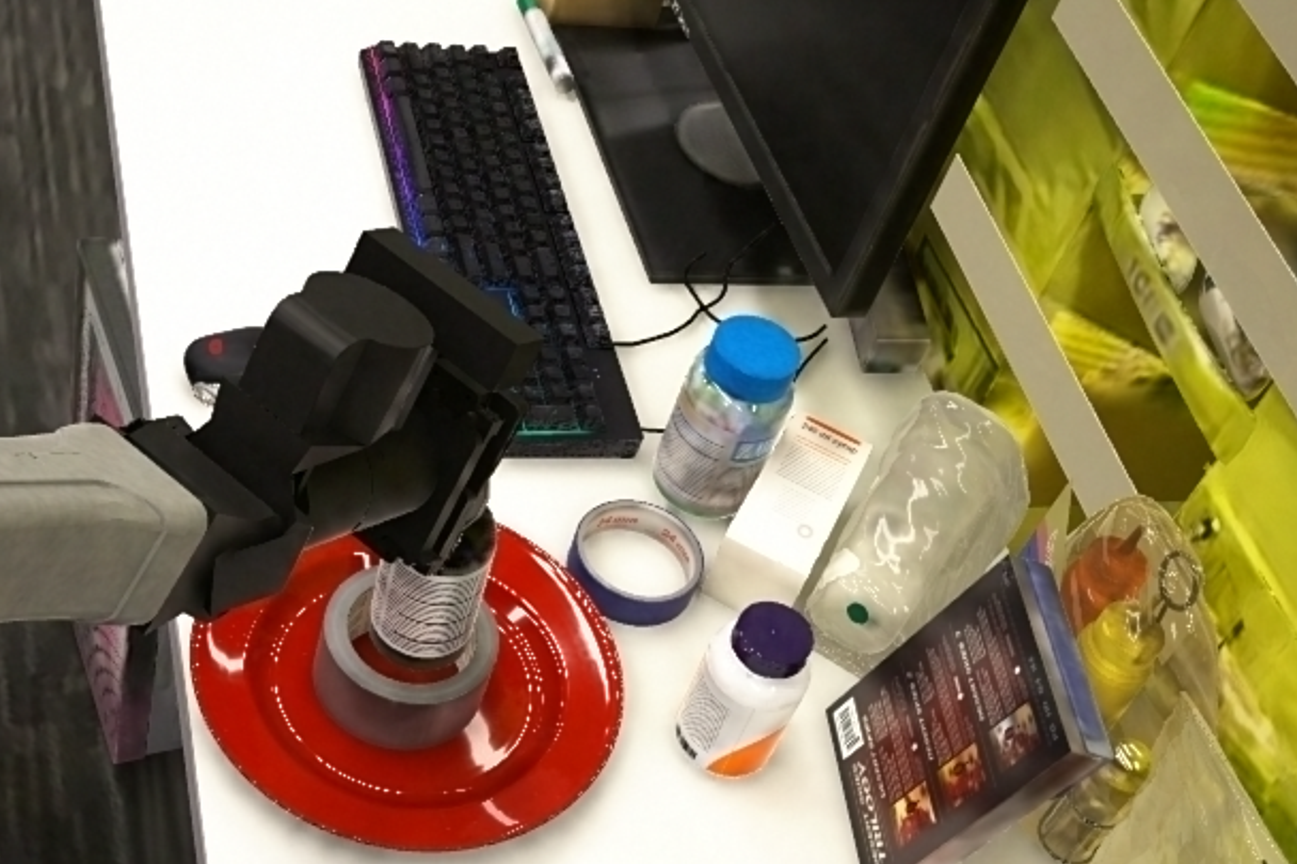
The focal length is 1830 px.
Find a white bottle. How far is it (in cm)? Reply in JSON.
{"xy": [724, 696], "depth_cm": 106.3}
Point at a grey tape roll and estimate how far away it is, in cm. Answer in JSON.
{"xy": [382, 702], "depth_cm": 103.3}
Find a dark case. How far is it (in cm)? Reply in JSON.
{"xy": [967, 771], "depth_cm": 104.1}
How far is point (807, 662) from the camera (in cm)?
107.3
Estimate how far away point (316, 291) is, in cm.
73.8
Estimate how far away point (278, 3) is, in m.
1.511
